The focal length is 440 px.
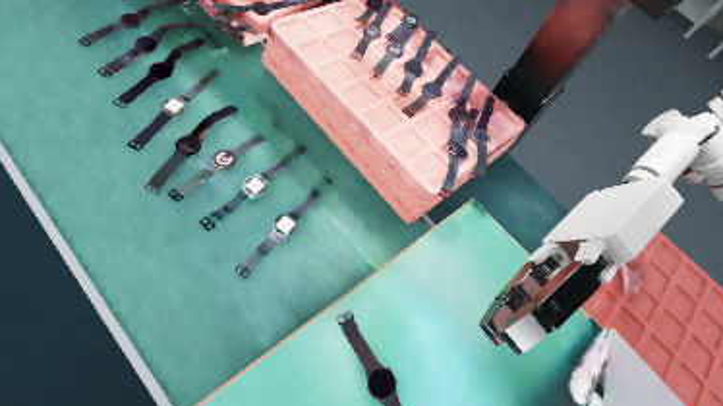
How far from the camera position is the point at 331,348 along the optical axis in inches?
26.70

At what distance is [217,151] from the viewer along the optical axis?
867 millimetres

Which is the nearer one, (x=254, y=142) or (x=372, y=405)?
(x=372, y=405)

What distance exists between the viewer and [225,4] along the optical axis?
97.8cm

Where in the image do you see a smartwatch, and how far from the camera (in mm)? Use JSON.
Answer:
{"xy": [186, 188], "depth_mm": 824}

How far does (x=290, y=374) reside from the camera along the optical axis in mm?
651

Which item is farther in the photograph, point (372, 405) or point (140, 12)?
point (140, 12)

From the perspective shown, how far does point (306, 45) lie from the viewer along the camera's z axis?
90.3 cm

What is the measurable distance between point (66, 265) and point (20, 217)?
0.11 meters

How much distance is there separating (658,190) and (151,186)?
2.591 ft

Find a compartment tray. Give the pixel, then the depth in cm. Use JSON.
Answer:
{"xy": [345, 76], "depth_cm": 88.7}

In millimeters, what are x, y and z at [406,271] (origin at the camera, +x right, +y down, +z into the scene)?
(82, 113, 763)

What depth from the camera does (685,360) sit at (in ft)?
2.74

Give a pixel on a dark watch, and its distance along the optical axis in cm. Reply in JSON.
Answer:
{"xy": [449, 186], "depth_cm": 78.9}

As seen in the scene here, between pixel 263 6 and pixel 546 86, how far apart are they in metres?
0.73

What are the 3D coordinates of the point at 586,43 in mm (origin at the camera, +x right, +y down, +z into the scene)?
(529, -374, 958)

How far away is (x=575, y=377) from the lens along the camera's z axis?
727 mm

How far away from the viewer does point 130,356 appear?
0.67m

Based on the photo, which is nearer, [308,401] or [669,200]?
[669,200]

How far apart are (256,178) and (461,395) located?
20.15 inches
